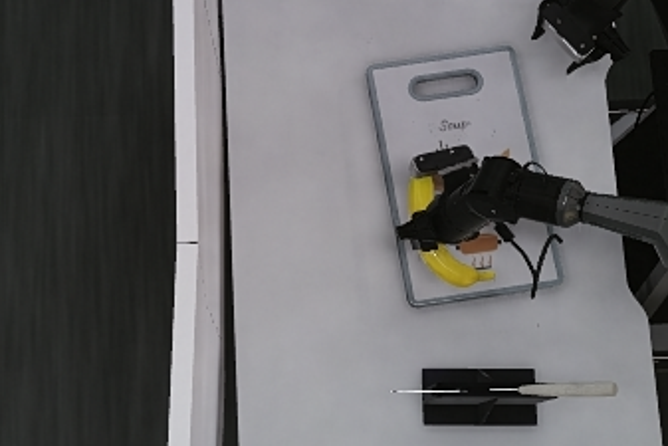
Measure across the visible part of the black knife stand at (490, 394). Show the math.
Actual span ≈ 8.0 cm
Edge pixels: (490, 368), (490, 426)
Span in pixels = 426 - 368 = 58 px
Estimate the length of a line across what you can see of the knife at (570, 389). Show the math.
Actual span ≈ 16.0 cm
Edge pixels: (492, 389), (618, 389)
Span in pixels = 618 - 492 = 126 px
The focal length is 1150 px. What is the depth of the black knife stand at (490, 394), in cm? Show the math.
Distance = focal length · actual span / span in pixels = 1150 · 8.0 / 58 = 158.6 cm
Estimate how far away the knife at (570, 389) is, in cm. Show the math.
Distance = focal length · actual span / span in pixels = 1150 · 16.0 / 126 = 146.0 cm
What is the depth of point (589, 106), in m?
1.72
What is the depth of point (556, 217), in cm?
132.4
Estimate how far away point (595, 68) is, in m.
1.73
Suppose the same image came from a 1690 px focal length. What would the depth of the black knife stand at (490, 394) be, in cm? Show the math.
Distance = focal length · actual span / span in pixels = 1690 · 8.0 / 58 = 233.1 cm
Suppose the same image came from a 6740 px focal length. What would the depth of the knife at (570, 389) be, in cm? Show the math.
Distance = focal length · actual span / span in pixels = 6740 · 16.0 / 126 = 855.9 cm
